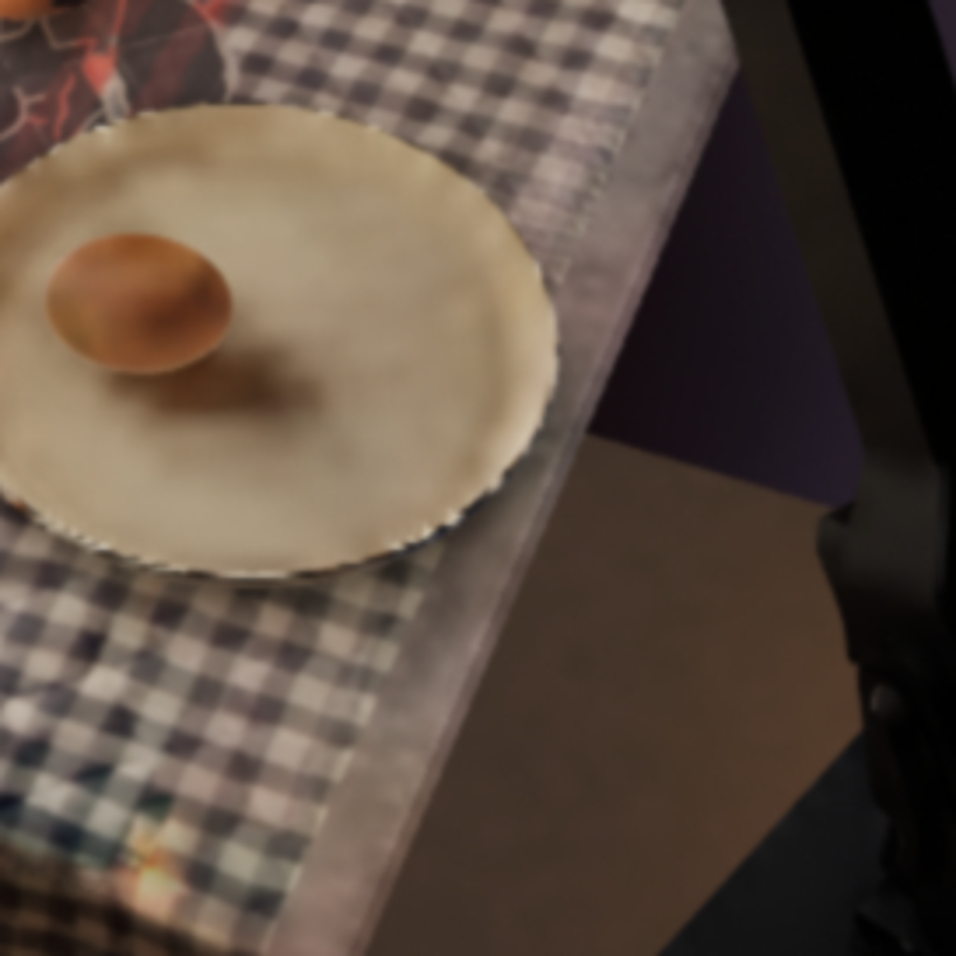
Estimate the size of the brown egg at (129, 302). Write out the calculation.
Actual size ≈ 5.9 cm
Opposite edges: (45, 302), (233, 302)
Apparent size = 233 − 45 = 188 px
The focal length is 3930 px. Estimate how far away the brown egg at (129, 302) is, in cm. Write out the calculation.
Distance from the camera = focal length × actual size / apparent size = 3930 × 5.9 / 188 = 123.3 cm
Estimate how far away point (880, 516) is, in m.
1.011
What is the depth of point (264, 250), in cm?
127.7
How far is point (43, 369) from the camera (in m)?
1.246
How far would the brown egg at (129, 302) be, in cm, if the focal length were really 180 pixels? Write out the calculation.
Distance from the camera = focal length × actual size / apparent size = 180 × 5.9 / 188 = 5.6 cm
